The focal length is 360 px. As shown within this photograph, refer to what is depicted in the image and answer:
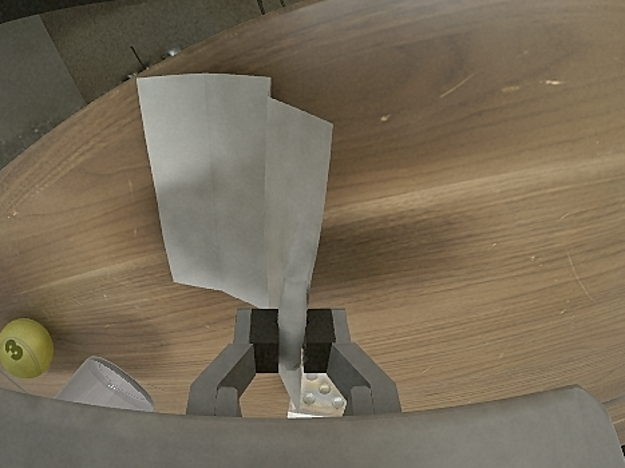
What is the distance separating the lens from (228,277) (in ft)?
0.744

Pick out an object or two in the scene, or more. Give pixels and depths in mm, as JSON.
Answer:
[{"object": "white folded sheet", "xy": [253, 205], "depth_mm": 186}, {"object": "yellow tennis ball", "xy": [27, 352], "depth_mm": 265}]

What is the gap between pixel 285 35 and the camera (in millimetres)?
149

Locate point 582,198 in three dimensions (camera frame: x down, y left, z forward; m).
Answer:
(-0.025, -0.166, 0.180)

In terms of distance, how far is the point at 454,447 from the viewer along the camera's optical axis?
7.3cm

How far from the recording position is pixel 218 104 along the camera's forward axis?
0.162 meters

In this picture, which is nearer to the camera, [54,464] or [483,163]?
[54,464]

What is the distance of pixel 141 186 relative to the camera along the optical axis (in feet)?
0.661

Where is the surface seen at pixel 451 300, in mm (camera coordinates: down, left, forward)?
(44, -98, 238)

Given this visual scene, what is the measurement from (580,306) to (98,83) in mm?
1305

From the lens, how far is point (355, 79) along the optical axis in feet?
0.523

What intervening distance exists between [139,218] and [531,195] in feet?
0.790

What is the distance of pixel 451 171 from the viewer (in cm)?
18.3

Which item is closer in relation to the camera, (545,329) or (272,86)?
(272,86)

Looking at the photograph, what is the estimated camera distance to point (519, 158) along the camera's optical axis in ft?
0.567

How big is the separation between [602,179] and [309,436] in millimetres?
218

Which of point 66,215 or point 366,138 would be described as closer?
point 366,138

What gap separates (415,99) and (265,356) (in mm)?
133
